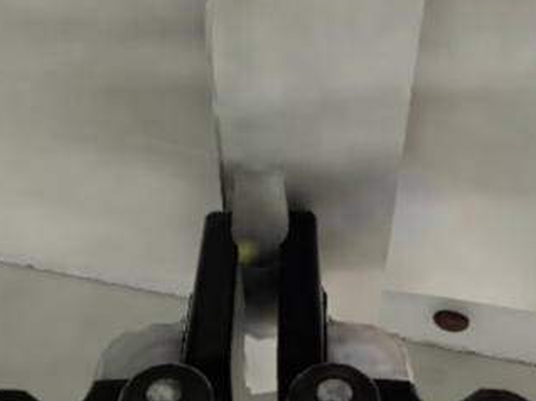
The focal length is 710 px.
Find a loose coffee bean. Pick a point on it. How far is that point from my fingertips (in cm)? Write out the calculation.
Where the fingertips would meet: at (263, 253), depth: about 13.4 cm
Loose coffee bean: at (447, 319), depth: about 20.7 cm
Ahead = object depth - fingertip depth = 20.7 - 13.4 = 7.3 cm
Right of the fingertips: about 5.1 cm
Down from the fingertips: about 3.0 cm
Straight-line distance = sqrt(ahead^2 + right^2 + down^2) = sqrt(7.3^2 + 5.1^2 + 3.0^2) = 9.4 cm
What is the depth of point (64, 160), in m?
0.198
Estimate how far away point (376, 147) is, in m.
0.123
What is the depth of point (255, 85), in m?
0.109
